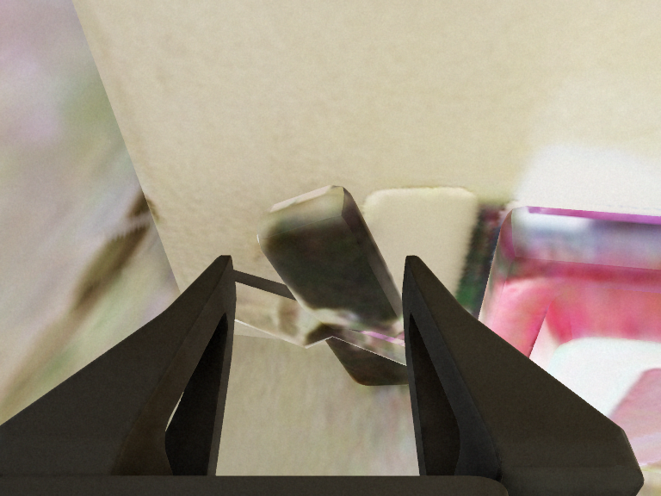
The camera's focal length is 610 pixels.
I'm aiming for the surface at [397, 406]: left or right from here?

right

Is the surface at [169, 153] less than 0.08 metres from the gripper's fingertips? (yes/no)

yes

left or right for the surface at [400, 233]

right

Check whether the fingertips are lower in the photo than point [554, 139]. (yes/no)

yes

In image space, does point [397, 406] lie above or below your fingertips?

below

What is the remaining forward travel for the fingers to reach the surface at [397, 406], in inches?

approx. 0.2 inches

